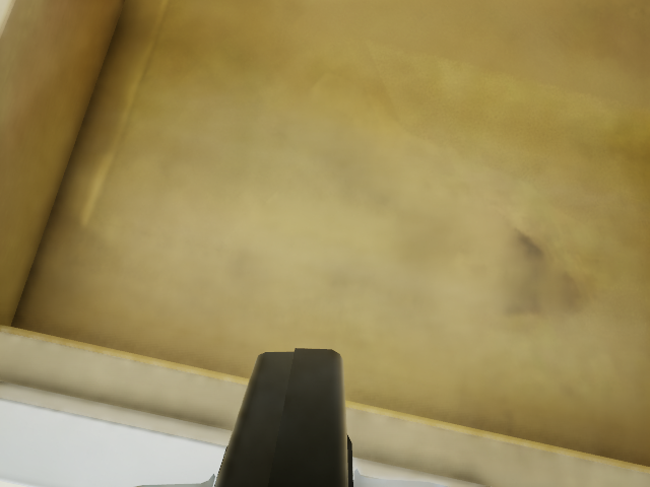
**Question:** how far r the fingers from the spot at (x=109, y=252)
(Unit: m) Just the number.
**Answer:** 0.212

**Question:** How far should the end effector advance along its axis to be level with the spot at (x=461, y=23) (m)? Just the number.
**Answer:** 0.256

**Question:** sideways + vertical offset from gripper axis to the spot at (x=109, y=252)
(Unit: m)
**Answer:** 0.100 left, 0.012 down

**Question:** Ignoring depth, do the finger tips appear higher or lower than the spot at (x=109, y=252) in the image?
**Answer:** lower

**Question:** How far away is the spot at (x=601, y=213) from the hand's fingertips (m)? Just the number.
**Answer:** 0.267

